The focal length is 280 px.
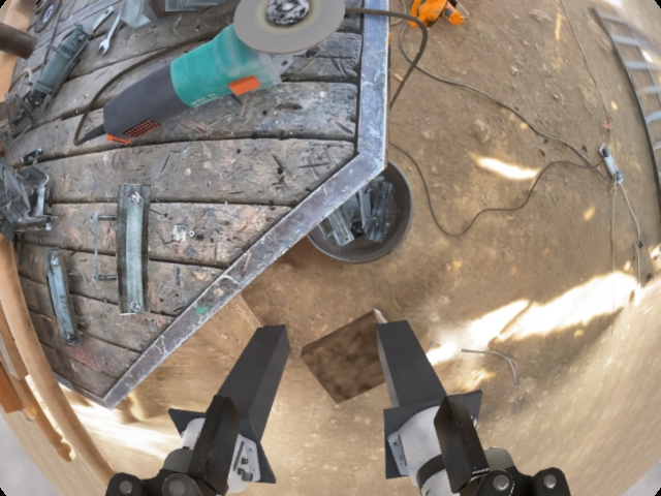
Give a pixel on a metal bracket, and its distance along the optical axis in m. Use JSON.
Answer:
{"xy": [57, 84], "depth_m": 0.273}

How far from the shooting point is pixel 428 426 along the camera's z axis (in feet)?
1.358

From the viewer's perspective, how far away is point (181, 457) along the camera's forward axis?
0.069 metres

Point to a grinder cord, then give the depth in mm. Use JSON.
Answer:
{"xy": [124, 71], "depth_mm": 275}

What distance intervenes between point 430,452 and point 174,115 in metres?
0.611

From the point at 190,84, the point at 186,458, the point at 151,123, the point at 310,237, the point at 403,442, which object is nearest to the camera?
the point at 186,458

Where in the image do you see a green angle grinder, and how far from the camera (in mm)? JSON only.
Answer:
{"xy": [253, 29], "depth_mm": 187}

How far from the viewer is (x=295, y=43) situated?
18.9 centimetres

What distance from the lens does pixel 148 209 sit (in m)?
0.310

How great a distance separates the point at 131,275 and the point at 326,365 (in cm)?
87.3

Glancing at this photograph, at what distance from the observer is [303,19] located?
0.611ft

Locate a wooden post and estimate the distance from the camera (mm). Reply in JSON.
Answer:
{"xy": [37, 359], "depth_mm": 328}

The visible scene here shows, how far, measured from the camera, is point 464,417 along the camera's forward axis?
0.083 m

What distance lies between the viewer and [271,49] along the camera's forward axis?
0.625 feet

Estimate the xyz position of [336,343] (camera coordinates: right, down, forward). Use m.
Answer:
(0.021, 0.356, 1.009)

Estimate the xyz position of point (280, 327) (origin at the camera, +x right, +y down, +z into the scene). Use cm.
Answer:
(-19.5, 30.8, 105.6)

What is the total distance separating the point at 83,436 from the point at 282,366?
0.697 metres

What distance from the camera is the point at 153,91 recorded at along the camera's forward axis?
0.738 ft

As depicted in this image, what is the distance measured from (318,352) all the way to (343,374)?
0.139m

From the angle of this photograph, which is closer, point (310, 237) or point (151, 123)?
point (151, 123)

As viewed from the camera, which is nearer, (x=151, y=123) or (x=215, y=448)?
(x=215, y=448)
